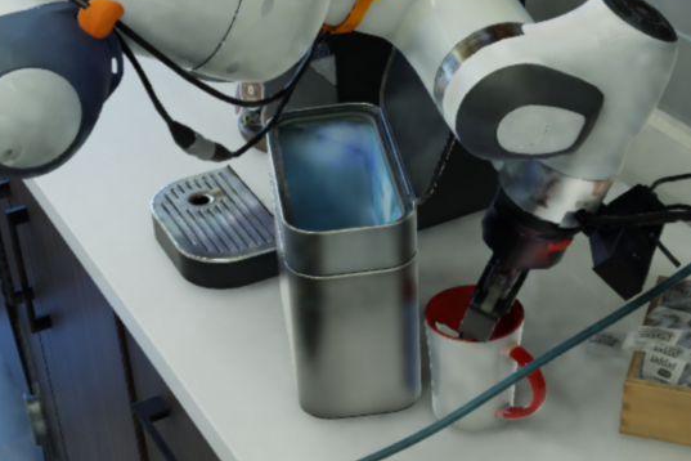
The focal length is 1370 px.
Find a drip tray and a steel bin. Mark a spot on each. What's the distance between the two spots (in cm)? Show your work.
Drip tray: pixel (219, 216), depth ≈ 158.1 cm
Steel bin: pixel (335, 274), depth ≈ 123.0 cm
Offset in the image plane ≈ 12.5 cm
Depth offset = 158.1 - 123.0 = 35.1 cm
Total distance = √(offset in the image plane² + depth offset²) = √(12.5² + 35.1²) = 37.3 cm
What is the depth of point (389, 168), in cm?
129.4
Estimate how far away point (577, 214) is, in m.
1.104
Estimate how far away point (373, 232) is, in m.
1.205
